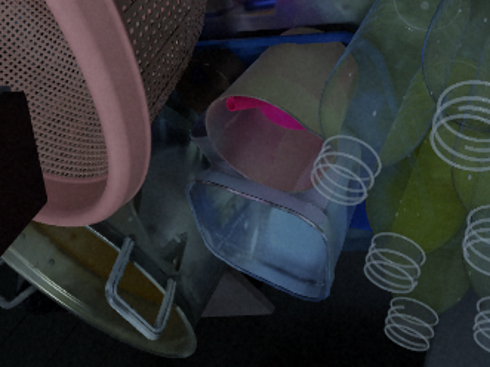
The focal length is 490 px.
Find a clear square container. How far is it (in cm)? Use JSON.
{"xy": [231, 209], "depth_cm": 51.3}
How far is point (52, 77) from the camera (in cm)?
47.5
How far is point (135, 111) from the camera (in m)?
0.228
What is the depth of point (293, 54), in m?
0.372
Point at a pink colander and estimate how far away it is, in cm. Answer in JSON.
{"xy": [111, 56], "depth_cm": 20.2}
